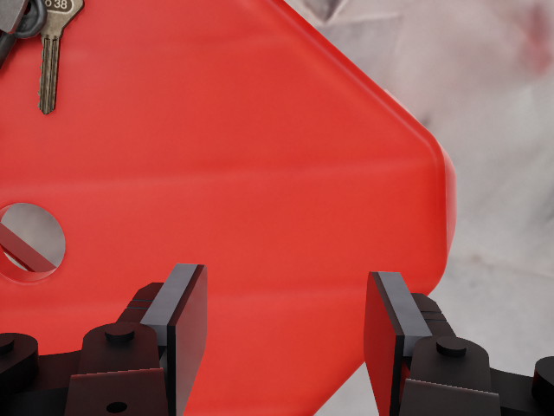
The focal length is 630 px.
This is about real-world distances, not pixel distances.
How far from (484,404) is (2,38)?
0.717ft

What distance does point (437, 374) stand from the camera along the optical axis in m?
0.097

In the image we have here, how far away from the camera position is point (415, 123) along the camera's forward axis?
244 mm

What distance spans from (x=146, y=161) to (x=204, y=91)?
0.117 feet

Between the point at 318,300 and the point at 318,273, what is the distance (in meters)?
0.011

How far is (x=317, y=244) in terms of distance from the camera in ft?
0.827

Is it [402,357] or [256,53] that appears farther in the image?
[256,53]

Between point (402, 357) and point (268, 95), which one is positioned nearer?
point (402, 357)

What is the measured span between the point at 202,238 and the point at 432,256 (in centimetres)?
9.2

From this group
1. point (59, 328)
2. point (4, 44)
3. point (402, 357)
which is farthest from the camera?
point (59, 328)

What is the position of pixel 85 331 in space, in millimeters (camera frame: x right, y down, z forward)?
(-79, 51, 261)

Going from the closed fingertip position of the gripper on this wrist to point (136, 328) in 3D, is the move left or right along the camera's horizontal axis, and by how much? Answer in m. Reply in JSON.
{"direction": "left", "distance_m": 0.026}

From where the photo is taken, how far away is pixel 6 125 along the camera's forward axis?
0.805 ft

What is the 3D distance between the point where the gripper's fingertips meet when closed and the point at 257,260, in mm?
108

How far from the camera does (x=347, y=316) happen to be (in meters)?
0.257

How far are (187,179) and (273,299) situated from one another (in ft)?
0.195

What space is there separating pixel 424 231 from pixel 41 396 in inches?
7.09

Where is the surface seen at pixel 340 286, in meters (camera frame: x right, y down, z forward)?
(0.026, 0.032, 0.255)

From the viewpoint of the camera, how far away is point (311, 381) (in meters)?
0.263

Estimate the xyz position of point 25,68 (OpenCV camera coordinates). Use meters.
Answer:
(-0.096, -0.053, 0.241)

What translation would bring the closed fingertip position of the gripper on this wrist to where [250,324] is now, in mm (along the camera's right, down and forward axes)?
(-13, 23, 113)

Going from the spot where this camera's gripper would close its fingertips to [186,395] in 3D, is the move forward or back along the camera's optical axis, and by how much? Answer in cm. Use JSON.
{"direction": "back", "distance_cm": 1.8}

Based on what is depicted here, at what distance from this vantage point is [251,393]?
26.4 centimetres

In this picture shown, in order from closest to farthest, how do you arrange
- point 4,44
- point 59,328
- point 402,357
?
point 402,357 → point 4,44 → point 59,328

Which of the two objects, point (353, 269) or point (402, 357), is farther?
point (353, 269)

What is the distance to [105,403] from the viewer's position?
0.077 metres

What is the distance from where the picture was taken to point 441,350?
10.3 centimetres
